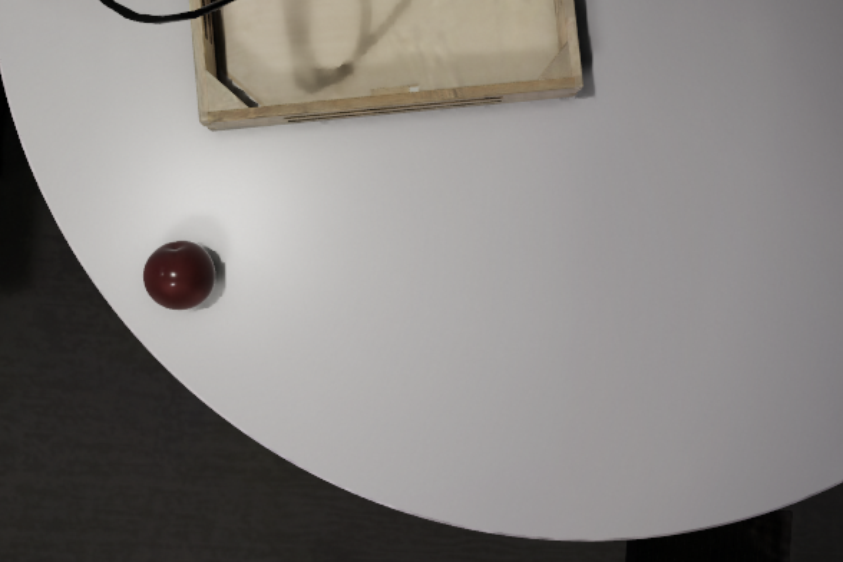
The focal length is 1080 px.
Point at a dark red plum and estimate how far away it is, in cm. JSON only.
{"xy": [184, 275], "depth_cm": 82.3}
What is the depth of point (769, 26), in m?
0.922
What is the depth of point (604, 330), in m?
0.892
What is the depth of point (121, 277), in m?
0.869
